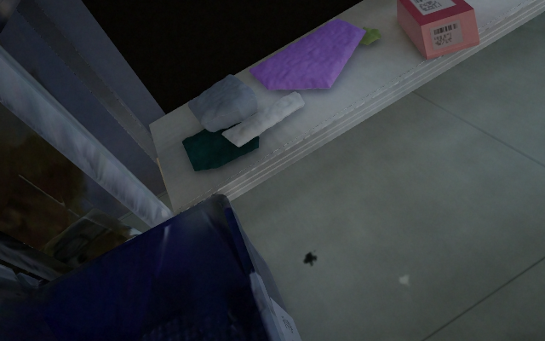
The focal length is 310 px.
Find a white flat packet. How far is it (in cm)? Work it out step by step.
Pixel: (250, 126)
Opposite edges: (229, 140), (302, 98)
Apparent size = √((302 − 229)² + (140 − 98)²) = 84 px
Physical size ≈ 19.7 cm
Distance = focal length × physical size / apparent size = 310 × 19.7 / 84 = 72.7 cm
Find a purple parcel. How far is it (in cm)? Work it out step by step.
Pixel: (323, 52)
Opposite edges: (270, 90), (366, 32)
Apparent size = √((366 − 270)² + (90 − 32)²) = 112 px
Physical size ≈ 29.2 cm
Distance = focal length × physical size / apparent size = 310 × 29.2 / 112 = 80.8 cm
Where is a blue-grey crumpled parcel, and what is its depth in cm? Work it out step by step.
Pixel: (238, 106)
Opposite edges: (199, 122), (250, 87)
Apparent size = √((250 − 199)² + (122 − 87)²) = 62 px
Physical size ≈ 14.4 cm
Distance = focal length × physical size / apparent size = 310 × 14.4 / 62 = 72.0 cm
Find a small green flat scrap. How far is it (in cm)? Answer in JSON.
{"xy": [366, 38], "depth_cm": 79.9}
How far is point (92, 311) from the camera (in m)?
0.681
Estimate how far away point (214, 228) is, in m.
0.652
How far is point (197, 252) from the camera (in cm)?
68.0
